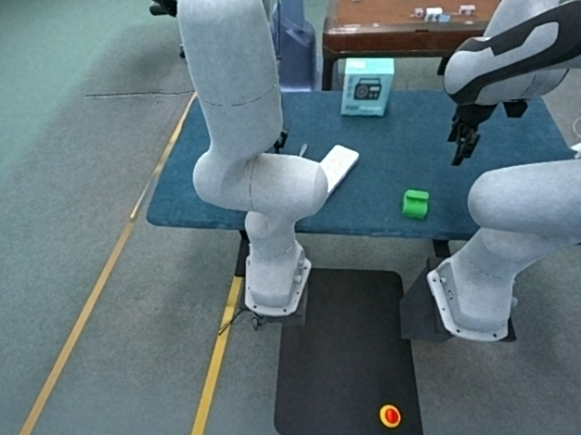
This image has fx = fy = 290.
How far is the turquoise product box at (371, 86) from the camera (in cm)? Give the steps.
True size ≈ 16.6 cm
Endpoints: (344, 84), (389, 88)
Apparent size = sqrt((389 - 344)^2 + (88 - 84)^2) = 45 px
Depth = focal length * true size / apparent size = 290 * 16.6 / 45 = 107.0 cm
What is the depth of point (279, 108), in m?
0.40
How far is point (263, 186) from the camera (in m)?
0.49
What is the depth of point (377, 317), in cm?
129.3
